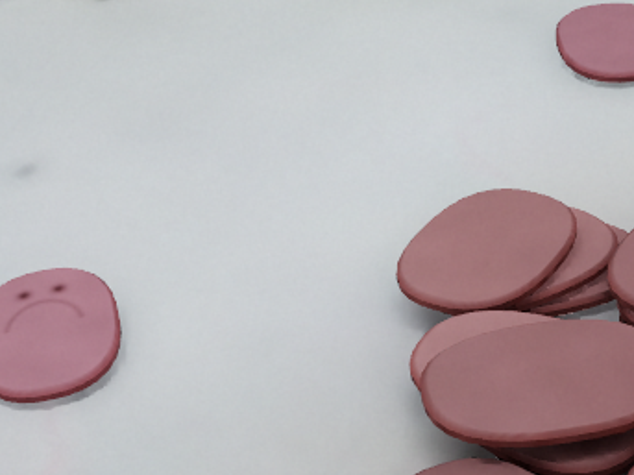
The surface at 627,361 appears at a camera distance of 186 millimetres.
The segment joining the surface at 61,272 and the surface at 459,222 has a length of 69 millimetres.
In this image, the depth of the surface at 413,278 is roughly 212 millimetres.
